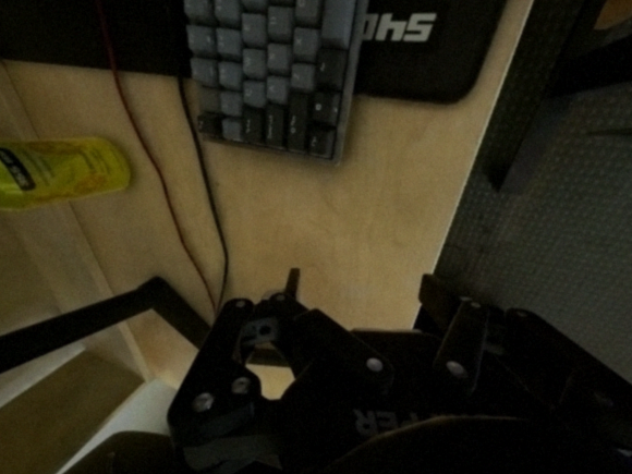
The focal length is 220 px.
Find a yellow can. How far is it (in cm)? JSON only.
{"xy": [47, 180], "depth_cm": 22.7}
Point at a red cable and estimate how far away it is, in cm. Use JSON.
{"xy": [136, 130], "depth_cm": 26.1}
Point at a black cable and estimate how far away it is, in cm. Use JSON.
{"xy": [187, 113], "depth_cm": 23.3}
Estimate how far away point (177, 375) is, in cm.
56.4
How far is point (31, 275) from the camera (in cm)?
52.3
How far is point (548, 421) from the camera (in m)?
0.062
